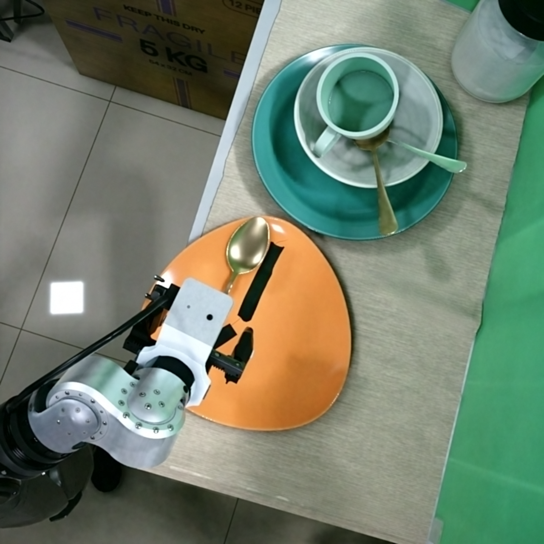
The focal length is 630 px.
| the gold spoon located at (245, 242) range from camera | 74 centimetres |
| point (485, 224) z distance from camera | 77 centimetres |
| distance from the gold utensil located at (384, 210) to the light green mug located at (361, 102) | 16 centimetres |
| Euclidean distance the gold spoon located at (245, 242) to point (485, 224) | 30 centimetres |
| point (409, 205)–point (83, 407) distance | 45 centimetres |
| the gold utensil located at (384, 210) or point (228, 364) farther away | the gold utensil located at (384, 210) |
